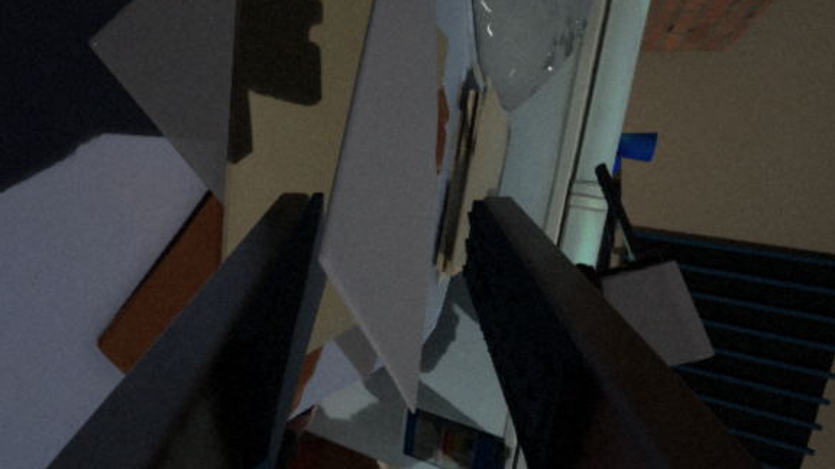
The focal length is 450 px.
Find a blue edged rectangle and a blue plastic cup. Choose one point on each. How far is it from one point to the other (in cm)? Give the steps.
Blue edged rectangle: pixel (475, 456), depth ≈ 74.3 cm
Blue plastic cup: pixel (636, 148), depth ≈ 80.9 cm
Difference across the image ≈ 60.7 cm
Depth difference = 80.9 − 74.3 = 6.6 cm
Distance = √(difference across the image² + depth difference²) = √(60.7² + 6.6²) = 61.1 cm
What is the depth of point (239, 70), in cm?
13.3
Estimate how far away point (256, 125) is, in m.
0.145
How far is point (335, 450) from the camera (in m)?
1.690
